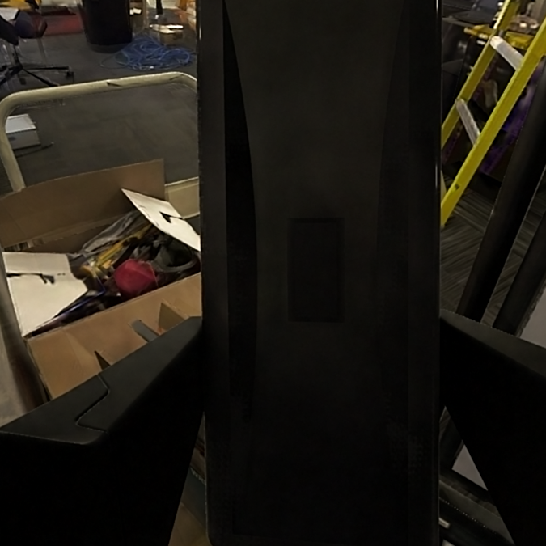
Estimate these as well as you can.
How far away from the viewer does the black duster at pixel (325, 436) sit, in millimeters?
95 millimeters.

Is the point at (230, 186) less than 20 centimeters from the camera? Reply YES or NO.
YES

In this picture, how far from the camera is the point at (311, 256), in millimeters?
Looks like 90 millimeters.

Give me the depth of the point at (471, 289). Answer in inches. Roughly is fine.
16 inches, roughly.

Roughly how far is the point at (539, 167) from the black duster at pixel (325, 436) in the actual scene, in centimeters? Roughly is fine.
About 31 centimeters apart.

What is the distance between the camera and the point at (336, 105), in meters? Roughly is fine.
0.08 meters from the camera.

